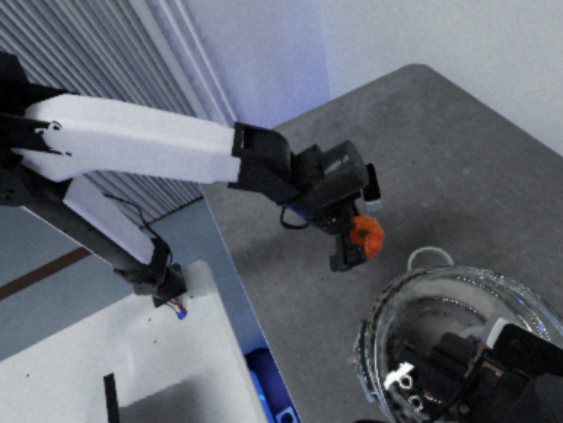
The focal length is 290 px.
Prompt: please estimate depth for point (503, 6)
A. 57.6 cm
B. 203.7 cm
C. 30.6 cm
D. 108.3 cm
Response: A.

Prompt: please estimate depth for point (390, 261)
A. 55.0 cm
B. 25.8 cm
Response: A.

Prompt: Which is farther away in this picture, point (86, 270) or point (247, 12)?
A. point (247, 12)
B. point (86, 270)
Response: B.

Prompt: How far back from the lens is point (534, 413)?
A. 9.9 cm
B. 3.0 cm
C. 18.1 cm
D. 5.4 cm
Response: A.

